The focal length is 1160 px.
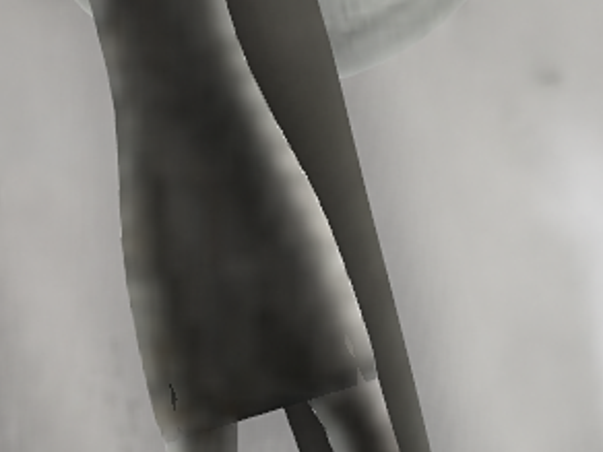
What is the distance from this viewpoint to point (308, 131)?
0.099 metres

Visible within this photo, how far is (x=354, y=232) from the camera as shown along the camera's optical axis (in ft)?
0.327

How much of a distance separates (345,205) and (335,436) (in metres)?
0.020

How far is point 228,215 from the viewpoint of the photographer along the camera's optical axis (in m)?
0.092

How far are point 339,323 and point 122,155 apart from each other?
2.2cm

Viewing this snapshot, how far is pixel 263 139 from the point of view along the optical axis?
92mm

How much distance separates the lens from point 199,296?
9.3 centimetres

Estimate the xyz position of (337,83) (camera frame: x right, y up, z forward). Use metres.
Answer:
(0.003, 0.012, 0.100)

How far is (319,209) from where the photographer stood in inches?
3.67

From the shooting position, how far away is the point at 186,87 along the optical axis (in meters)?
0.090

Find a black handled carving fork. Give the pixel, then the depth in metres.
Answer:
(195, 267), 0.092 metres

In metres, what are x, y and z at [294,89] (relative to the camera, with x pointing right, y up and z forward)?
(-0.001, 0.011, 0.099)

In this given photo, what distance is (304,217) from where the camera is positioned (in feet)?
0.305

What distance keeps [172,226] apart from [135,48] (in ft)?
0.045

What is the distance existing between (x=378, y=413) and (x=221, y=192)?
0.022 m
